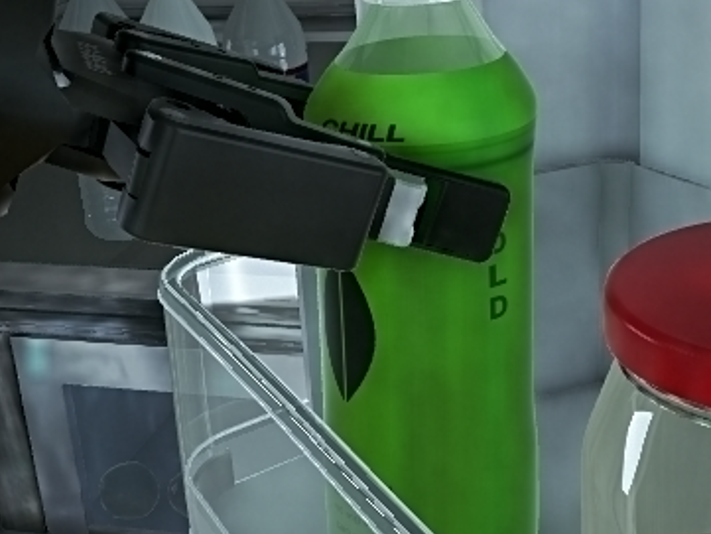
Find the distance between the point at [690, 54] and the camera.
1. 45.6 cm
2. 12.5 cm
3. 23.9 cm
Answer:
1.
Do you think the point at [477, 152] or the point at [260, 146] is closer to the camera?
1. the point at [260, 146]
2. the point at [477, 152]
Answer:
1.
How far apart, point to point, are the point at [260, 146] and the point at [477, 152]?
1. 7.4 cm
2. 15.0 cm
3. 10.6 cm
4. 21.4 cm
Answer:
1.
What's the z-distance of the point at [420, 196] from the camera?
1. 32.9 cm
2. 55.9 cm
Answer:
1.
